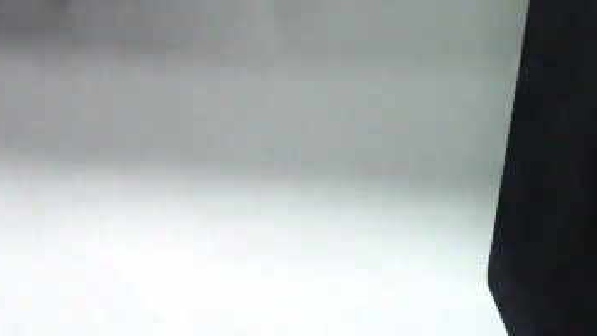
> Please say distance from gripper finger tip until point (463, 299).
0.068m.
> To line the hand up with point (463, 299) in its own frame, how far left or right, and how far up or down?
Right: 0.033m / down: 0.042m.
